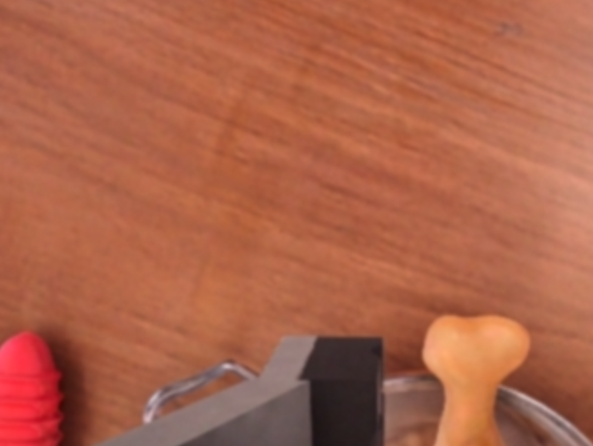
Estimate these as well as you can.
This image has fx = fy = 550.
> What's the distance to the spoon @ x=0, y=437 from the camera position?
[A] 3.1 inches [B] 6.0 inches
B
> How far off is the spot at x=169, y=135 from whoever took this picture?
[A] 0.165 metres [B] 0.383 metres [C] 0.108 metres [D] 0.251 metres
A
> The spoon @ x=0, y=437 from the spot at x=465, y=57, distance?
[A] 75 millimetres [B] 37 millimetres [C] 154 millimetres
C
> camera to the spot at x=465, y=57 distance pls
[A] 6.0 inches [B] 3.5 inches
A
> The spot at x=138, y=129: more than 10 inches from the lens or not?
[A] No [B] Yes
A
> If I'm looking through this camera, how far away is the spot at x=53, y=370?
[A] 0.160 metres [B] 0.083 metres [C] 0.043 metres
A
